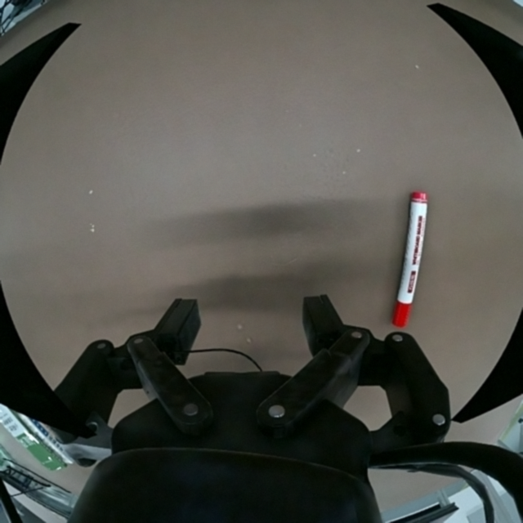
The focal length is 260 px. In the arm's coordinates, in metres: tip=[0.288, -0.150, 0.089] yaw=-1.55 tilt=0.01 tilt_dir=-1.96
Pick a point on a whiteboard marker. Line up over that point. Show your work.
Whiteboard marker: pixel (405, 293)
Where the gripper would land: (254, 270)
Gap right in the image ≈ 0.154 m
Gap up in the image ≈ -0.029 m
Image right, in the arm's axes = (cos(yaw), sin(yaw)) = (cos(-1.55), sin(-1.55)) = (0.021, -1.000)
Image up, in the arm's axes = (-sin(yaw), cos(yaw)) = (1.000, 0.021)
Move = gap right * image right + gap up * image up = 0.154 * (0.021, -1.000) + (-0.029) * (1.000, 0.021) = (-0.026, -0.155) m
Target = tip + move = (0.288, -0.150) + (-0.026, -0.155) = (0.262, -0.305) m
Distance to move = sqrt((-0.026)^2 + (-0.155)^2) = 0.157 m
Lined up already (within 0.02 m)? 0.157 >= 0.02, so no
